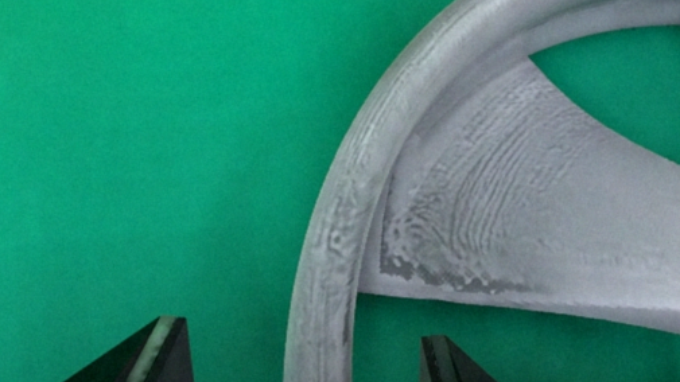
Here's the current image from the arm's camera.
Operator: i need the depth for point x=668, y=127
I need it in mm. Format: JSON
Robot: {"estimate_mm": 184}
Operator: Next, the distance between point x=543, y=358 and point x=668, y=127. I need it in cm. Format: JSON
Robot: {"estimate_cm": 9.8}
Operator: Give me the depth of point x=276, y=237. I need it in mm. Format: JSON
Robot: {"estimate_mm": 166}
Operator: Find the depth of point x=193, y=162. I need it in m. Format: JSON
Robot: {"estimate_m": 0.179}
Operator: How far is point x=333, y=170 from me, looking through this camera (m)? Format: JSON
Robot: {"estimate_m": 0.126}
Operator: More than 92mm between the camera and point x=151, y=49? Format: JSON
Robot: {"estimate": true}
